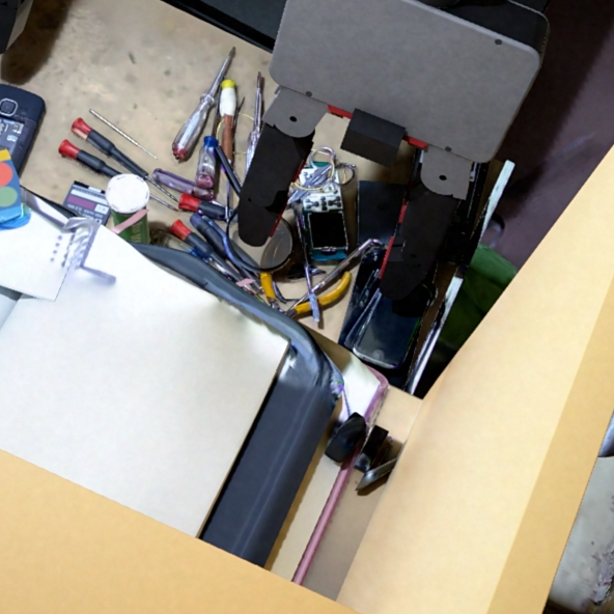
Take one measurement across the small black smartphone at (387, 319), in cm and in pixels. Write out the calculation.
True span ≈ 4.5 cm
Edges: (370, 312), (416, 331)
Apparent span = √((416 - 370)² + (331 - 312)²) = 50 px
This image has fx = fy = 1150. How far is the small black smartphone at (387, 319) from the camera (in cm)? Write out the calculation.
Distance = focal length × true span / apparent span = 1150 × 4.5 / 50 = 103.5 cm
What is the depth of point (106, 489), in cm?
77.0
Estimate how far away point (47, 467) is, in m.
0.776
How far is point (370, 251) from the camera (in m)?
1.078
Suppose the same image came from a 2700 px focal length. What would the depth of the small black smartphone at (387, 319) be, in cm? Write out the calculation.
Distance = focal length × true span / apparent span = 2700 × 4.5 / 50 = 243.0 cm
